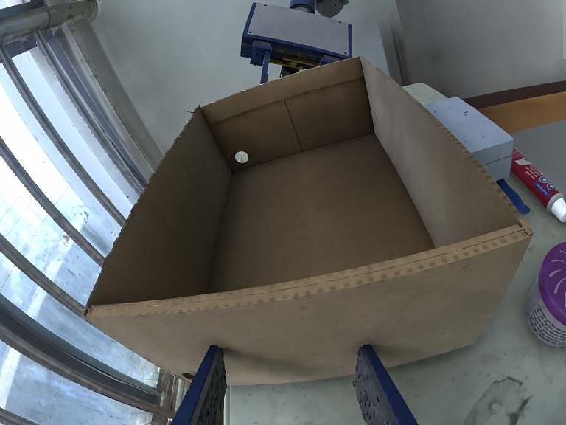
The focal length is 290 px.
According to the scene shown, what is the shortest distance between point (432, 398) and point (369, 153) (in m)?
0.253

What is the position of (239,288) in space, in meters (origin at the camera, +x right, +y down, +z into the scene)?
(-0.036, 0.063, 0.233)

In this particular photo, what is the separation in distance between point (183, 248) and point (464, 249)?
20.1 cm

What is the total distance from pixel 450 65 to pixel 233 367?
4.728 feet

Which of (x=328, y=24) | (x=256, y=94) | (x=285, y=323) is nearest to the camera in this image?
(x=285, y=323)

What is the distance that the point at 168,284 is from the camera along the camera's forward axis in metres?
0.192

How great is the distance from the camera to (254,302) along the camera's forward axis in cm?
9.5

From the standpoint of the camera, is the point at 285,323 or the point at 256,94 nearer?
the point at 285,323

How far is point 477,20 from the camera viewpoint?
0.890m

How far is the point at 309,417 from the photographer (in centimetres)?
15.9

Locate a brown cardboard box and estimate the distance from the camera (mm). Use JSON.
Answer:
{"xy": [264, 250], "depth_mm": 256}

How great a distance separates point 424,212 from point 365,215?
0.054 meters

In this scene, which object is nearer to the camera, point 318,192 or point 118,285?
point 118,285

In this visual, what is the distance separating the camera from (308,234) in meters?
0.253

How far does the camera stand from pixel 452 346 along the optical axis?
5.38 inches

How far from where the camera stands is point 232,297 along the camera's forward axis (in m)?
0.100

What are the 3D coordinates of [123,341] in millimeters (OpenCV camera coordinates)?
(-88, 71, 130)

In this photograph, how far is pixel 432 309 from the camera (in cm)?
10.2
